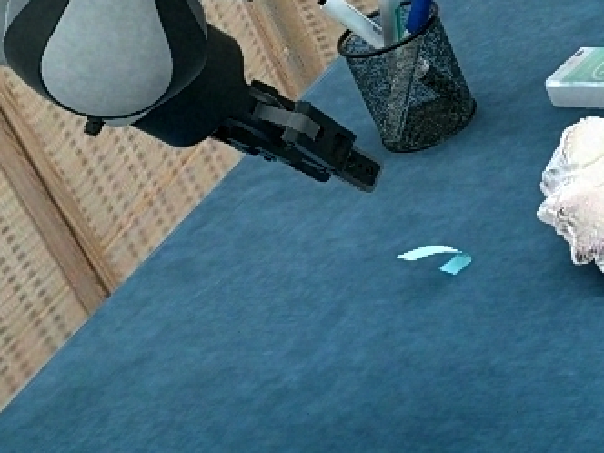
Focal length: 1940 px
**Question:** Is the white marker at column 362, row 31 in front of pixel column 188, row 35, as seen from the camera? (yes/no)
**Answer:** No

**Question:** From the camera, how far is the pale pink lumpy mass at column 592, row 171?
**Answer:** Around 1.25 m

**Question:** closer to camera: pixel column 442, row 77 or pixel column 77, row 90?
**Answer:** Pixel column 77, row 90

